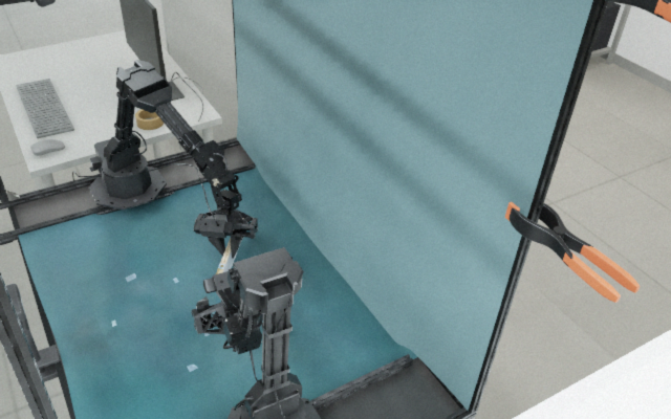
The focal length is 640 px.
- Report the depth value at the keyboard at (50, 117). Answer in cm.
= 222
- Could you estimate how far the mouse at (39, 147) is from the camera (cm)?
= 205
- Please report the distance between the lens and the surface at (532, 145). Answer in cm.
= 96
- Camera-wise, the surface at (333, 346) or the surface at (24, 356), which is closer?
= surface at (24, 356)
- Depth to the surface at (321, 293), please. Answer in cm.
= 162
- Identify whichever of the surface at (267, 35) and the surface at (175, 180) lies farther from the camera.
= surface at (175, 180)
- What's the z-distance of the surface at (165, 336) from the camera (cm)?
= 149
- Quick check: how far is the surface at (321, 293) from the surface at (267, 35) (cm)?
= 70
